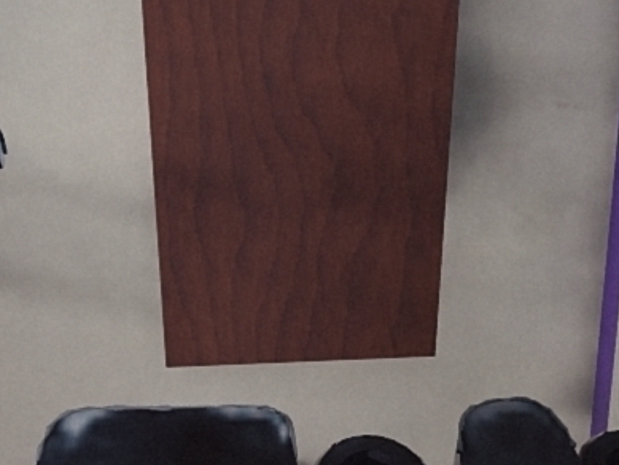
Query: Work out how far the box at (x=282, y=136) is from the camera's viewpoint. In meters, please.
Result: 0.155m
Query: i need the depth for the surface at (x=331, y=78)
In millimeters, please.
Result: 152mm
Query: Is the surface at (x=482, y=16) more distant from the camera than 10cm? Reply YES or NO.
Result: YES
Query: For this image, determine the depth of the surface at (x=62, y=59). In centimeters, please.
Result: 21.1cm
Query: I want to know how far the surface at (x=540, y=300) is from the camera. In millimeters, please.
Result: 255mm
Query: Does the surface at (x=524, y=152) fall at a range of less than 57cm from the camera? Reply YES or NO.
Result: YES
